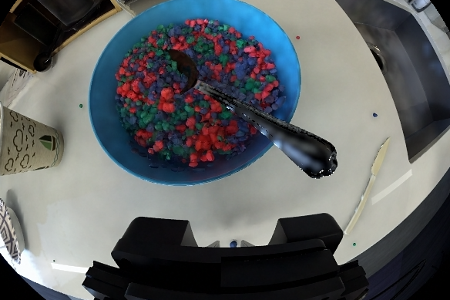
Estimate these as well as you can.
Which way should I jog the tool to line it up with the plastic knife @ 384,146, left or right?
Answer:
right
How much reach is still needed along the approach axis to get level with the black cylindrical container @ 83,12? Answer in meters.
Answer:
0.117
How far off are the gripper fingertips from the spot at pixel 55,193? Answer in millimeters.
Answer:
263
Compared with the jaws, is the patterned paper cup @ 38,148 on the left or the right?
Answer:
left
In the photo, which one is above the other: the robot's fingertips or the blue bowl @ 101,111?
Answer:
the blue bowl @ 101,111
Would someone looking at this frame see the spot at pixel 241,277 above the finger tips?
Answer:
no
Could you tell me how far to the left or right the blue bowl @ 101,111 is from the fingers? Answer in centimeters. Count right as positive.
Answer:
-11.3
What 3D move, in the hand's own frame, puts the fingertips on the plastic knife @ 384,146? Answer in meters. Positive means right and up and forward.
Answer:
0.212, 0.078, 0.055
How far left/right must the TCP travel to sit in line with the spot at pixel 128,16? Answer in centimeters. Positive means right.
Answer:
-16.3
